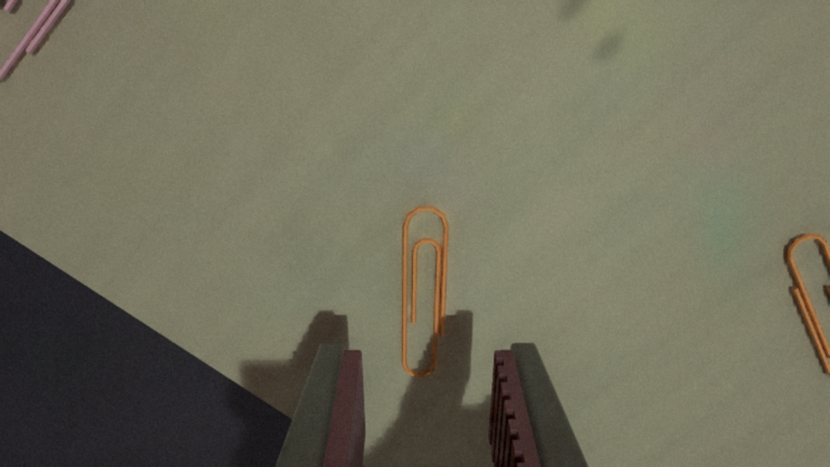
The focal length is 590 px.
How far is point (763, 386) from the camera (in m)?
0.155
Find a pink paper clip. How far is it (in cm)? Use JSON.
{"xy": [31, 48], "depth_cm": 11.6}
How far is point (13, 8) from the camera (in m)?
0.115
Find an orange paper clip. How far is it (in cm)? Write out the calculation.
Position in the image: (413, 253)
Edges: (402, 291), (446, 291)
Size in the image = 446 - 402 = 44 px
Actual size ≈ 1.0 cm
Distance = focal length × actual size / size in the image = 590 × 1.0 / 44 = 13.4 cm
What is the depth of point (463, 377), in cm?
15.3
